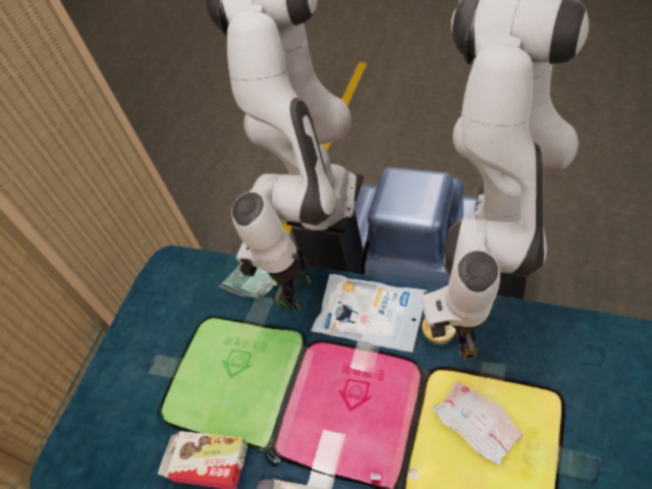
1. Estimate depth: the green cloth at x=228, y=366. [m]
1.49m from the camera.
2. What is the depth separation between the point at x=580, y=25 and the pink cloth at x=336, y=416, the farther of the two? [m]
By about 0.41m.
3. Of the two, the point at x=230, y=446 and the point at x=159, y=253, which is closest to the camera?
The nearer one is the point at x=230, y=446.
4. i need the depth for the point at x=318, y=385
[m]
1.41m.
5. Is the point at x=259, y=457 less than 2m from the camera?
yes
